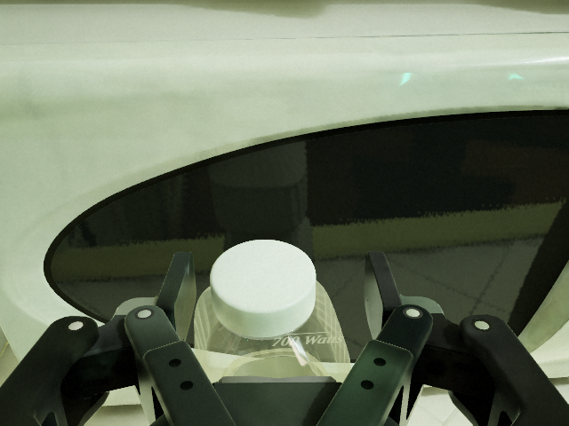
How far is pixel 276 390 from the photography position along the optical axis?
133 millimetres

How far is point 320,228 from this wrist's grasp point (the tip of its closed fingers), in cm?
8.3

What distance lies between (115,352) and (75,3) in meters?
0.228

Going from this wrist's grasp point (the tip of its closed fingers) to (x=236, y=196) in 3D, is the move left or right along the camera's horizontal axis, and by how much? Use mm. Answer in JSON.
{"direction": "left", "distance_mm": 23}

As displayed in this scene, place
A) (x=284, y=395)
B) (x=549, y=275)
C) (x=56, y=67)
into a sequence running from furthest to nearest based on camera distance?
1. (x=549, y=275)
2. (x=56, y=67)
3. (x=284, y=395)

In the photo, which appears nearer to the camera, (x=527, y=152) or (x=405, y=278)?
(x=527, y=152)

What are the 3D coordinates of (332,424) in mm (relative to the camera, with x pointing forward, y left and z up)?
(114, -10, -45)

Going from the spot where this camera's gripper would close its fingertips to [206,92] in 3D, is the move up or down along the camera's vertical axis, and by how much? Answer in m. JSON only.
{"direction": "up", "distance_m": 0.074}

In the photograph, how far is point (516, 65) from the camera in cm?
23.8

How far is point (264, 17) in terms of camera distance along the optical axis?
0.278 metres

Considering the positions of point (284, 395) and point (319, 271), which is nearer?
point (284, 395)

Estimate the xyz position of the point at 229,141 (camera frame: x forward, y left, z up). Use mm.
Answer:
(249, 26, 34)

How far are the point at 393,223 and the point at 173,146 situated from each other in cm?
12.4

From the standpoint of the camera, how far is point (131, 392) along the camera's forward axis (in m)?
0.357

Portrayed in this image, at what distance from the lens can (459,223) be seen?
29.3cm

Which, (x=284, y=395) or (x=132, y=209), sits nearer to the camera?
(x=284, y=395)

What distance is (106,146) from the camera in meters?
0.247

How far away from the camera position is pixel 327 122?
24.7 centimetres

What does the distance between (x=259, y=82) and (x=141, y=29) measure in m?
0.074

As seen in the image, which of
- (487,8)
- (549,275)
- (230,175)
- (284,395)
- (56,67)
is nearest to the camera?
(284,395)

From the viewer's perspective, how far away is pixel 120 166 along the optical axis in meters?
0.253

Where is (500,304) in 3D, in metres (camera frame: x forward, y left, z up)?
(0.336, -0.137, -0.058)

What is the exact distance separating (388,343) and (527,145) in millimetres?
169

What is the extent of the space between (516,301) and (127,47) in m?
0.271

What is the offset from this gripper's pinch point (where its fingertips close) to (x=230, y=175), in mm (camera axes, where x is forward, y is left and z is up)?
(56, 25, 40)

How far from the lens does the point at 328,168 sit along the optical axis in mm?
266
